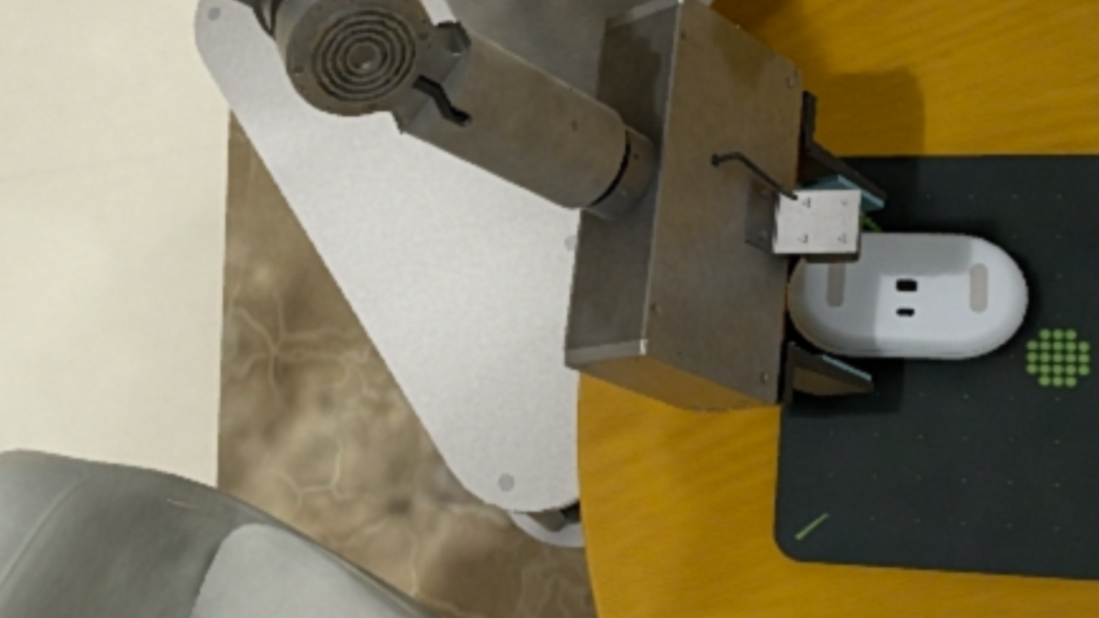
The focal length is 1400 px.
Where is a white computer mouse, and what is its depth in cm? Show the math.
Position in the image: (928, 302)
Endpoints: (788, 296), (1027, 296)
Size in pixels = 1027 − 788 = 239 px
Physical size ≈ 10.8 cm
Distance = focal length × physical size / size in pixels = 1400 × 10.8 / 239 = 63.3 cm
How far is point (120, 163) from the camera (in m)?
1.72
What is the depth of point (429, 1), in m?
1.19
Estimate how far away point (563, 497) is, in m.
1.04
